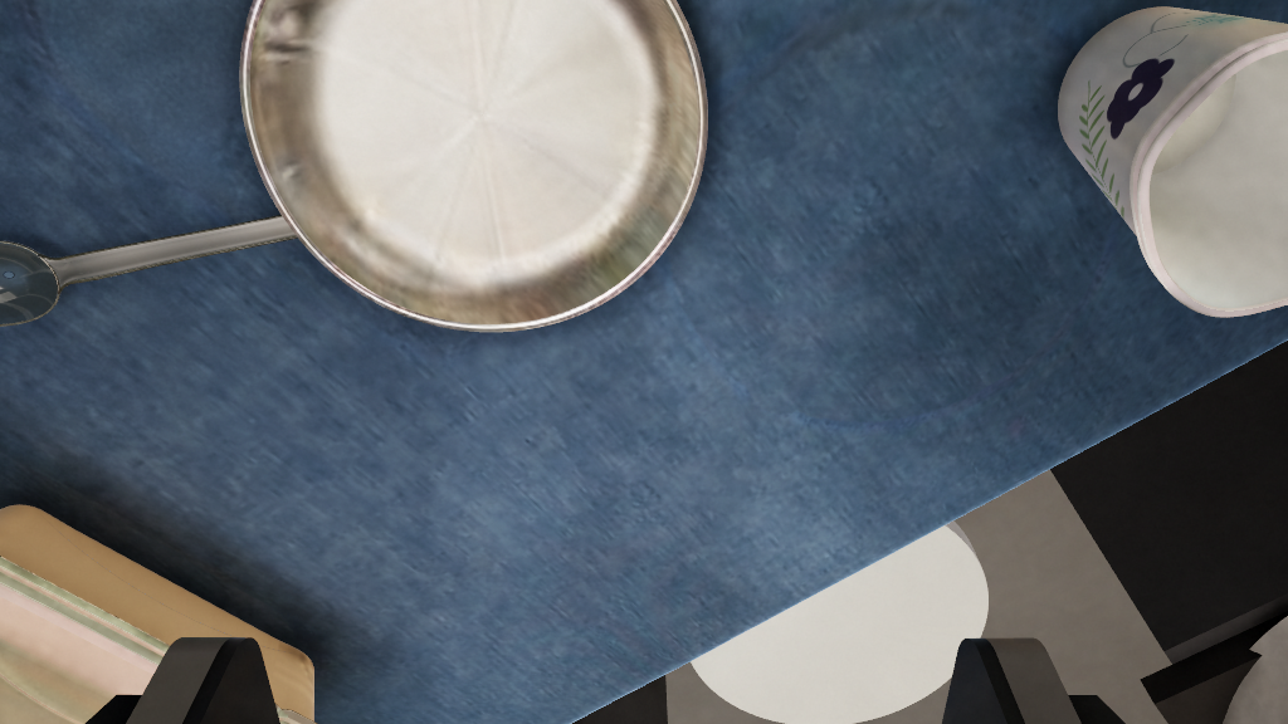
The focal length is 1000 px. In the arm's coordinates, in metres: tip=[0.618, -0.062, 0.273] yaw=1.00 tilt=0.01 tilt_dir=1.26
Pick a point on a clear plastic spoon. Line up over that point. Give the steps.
Clear plastic spoon: pixel (30, 294)
Where the gripper would land: (621, 102)
Offset right in the image ~ -0.199 m
Offset up in the image ~ -0.064 m
Image right, in the arm's axes = (cos(yaw), sin(yaw)) = (cos(1.00), sin(1.00)) = (0.540, 0.841)
Image up, in the arm's axes = (-sin(yaw), cos(yaw)) = (-0.841, 0.540)
Move = offset right * image right + offset up * image up = -0.199 * (0.540, 0.841) + (-0.064) * (-0.841, 0.540) = (-0.054, -0.202) m
New position = tip + move = (0.618, -0.062) + (-0.054, -0.202) = (0.564, -0.264) m
Length of the move = sqrt((-0.054)**2 + (-0.202)**2) = 0.209 m
Lined up already (within 0.02 m)? 0.209 >= 0.02, so no
